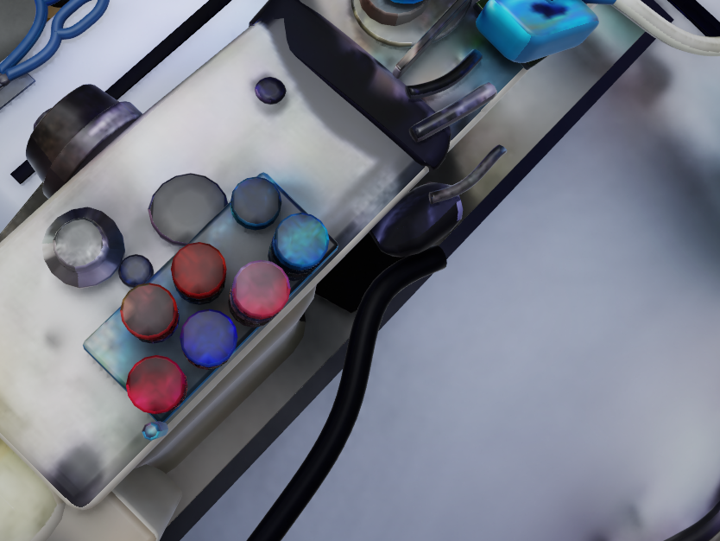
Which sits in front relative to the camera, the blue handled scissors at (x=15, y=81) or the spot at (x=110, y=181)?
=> The nearer one is the spot at (x=110, y=181).
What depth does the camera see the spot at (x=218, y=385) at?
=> Roughly 39.4 cm from the viewpoint.
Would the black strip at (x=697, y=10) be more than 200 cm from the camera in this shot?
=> No.
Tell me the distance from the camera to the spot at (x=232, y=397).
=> It's 54.7 cm away.
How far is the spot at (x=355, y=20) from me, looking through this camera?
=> About 38.7 cm from the camera.
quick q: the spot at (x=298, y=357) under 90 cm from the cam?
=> Yes.
